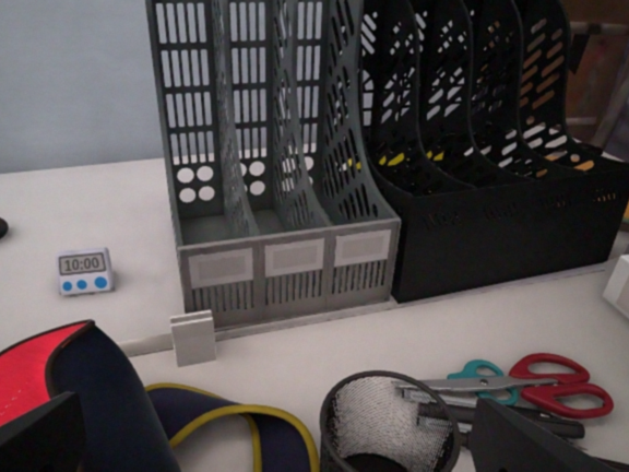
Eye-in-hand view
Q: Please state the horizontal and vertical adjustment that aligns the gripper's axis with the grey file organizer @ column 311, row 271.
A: Go 2.5 centimetres to the right and 14.5 centimetres down.
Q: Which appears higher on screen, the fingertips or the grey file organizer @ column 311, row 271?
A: In the photo, the grey file organizer @ column 311, row 271 appears higher than the fingertips.
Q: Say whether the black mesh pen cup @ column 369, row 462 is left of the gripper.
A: No.
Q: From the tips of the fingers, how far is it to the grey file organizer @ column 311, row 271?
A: I'd put it at 40.5 centimetres.
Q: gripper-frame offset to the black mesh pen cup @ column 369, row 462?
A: Measured from the fingertips in the tool frame, the black mesh pen cup @ column 369, row 462 lies 6.7 centimetres to the right, 23.6 centimetres down and 20.8 centimetres forward.
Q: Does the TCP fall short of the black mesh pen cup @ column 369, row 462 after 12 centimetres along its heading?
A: Yes.
